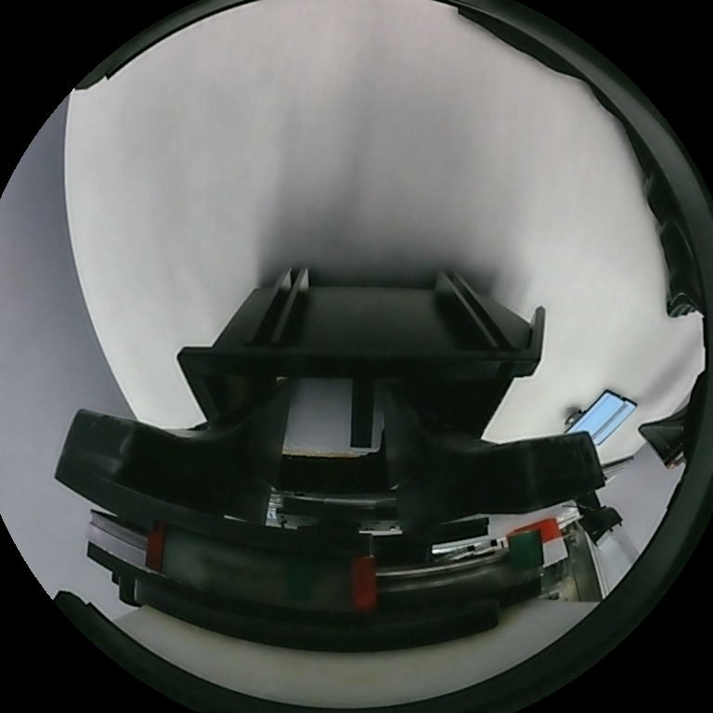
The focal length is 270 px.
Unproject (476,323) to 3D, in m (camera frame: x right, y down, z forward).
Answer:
(0.050, -0.014, 0.103)

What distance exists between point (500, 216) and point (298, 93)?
0.422 ft

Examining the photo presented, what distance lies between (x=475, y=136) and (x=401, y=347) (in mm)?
121

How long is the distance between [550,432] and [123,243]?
46.9cm

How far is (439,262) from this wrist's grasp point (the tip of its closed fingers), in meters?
0.090

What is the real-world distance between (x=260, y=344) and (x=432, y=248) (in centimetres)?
10.6

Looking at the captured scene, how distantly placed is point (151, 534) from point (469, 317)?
0.405ft

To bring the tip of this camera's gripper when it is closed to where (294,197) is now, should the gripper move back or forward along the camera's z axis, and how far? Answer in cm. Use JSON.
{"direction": "back", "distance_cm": 2.3}

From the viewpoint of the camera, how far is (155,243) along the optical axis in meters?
0.126

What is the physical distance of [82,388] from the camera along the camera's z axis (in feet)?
0.576

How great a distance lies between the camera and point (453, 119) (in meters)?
0.093

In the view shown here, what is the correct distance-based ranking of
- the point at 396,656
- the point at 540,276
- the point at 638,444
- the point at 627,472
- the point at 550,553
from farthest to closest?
the point at 550,553, the point at 627,472, the point at 638,444, the point at 540,276, the point at 396,656

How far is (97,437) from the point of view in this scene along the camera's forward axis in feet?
0.097

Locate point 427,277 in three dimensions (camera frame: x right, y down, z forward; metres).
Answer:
(0.042, -0.047, 0.151)

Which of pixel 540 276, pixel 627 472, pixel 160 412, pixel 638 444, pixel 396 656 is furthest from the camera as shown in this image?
pixel 627 472

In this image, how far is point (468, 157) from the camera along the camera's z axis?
0.347 ft

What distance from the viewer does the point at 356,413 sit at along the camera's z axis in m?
0.149

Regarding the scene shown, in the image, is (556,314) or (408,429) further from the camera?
(556,314)

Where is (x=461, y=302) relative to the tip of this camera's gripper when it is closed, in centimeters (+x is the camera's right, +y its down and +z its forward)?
(6.1, -3.8, -2.6)

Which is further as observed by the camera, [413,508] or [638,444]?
[638,444]

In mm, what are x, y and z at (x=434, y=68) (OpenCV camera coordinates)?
(39, -144, 74)

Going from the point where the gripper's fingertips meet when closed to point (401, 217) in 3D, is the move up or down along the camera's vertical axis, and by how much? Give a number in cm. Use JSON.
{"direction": "up", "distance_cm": 8.6}

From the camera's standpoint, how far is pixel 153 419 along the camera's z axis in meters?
0.237

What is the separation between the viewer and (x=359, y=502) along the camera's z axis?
0.361 m

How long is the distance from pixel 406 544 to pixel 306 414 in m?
0.097

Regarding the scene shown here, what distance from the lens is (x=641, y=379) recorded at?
22.8cm

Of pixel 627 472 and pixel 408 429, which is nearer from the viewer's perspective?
pixel 408 429
